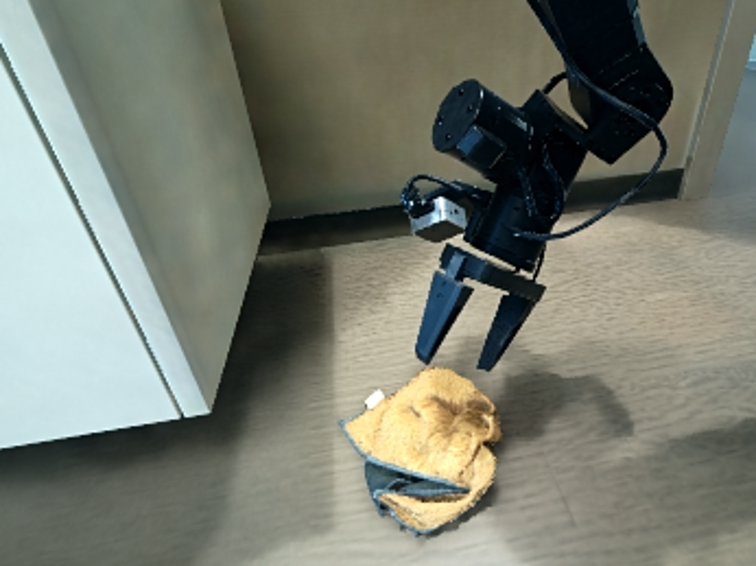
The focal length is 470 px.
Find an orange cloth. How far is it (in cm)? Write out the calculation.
Location: (431, 435)
Edge pixels: (367, 479), (498, 417)
Size in the image = √((498 - 367)² + (479 - 417)²) = 145 px
Actual size ≈ 12.8 cm
Depth = focal length × actual size / size in the image = 470 × 12.8 / 145 = 41.5 cm
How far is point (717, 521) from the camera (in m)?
0.36
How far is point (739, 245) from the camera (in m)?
0.70
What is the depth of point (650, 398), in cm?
46.5
